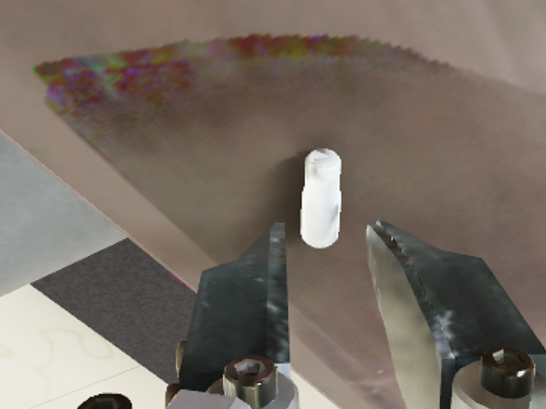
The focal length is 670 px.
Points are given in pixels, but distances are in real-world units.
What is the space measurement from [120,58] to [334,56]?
39 mm

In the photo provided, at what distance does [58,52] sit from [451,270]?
0.079 m

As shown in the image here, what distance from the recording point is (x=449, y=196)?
148mm

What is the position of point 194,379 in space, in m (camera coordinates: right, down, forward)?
(-0.009, 0.019, 0.075)

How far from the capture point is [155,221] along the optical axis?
0.153m

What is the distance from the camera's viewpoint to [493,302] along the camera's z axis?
8.6 centimetres

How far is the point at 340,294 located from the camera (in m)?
0.173

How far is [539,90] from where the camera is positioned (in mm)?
128

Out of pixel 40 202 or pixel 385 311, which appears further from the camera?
pixel 40 202

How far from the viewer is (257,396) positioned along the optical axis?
0.064 meters

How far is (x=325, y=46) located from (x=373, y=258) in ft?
0.133

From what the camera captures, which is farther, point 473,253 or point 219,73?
point 473,253

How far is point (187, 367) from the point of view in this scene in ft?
0.248

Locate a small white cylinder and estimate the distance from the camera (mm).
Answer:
[313, 200], 139 mm

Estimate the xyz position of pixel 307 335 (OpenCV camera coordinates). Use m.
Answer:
(0.010, 0.036, 0.185)

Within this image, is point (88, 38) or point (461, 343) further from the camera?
point (88, 38)

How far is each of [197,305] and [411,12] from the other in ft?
0.213

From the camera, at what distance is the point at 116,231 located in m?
0.457
